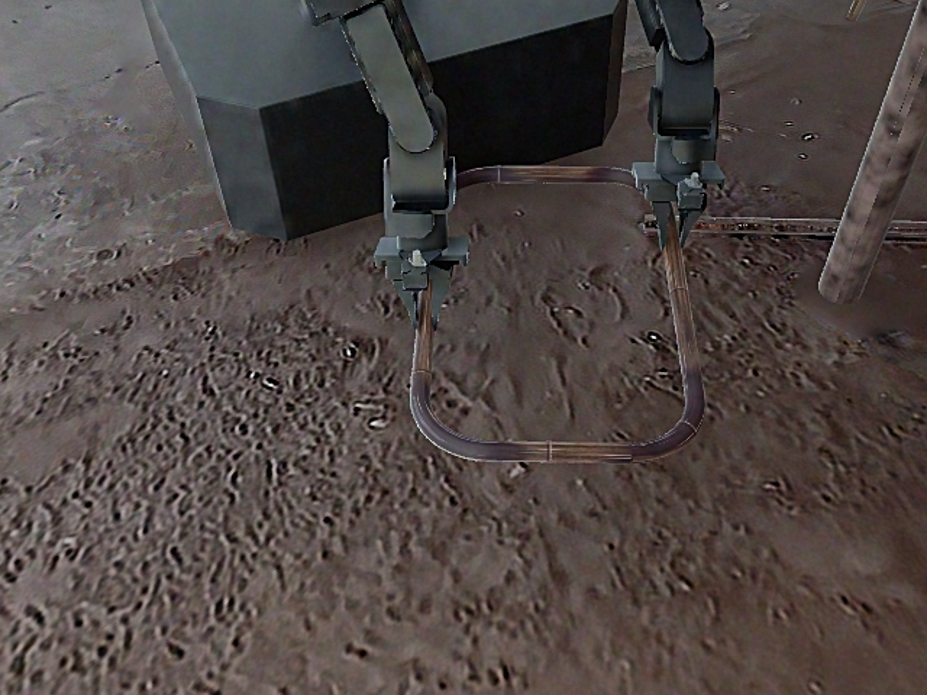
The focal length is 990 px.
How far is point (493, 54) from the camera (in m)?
1.26
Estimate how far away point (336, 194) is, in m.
1.31
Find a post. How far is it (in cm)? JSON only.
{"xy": [907, 135], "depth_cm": 108.1}
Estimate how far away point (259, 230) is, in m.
1.34
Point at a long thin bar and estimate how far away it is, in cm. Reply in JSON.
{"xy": [778, 226], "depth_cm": 136.0}
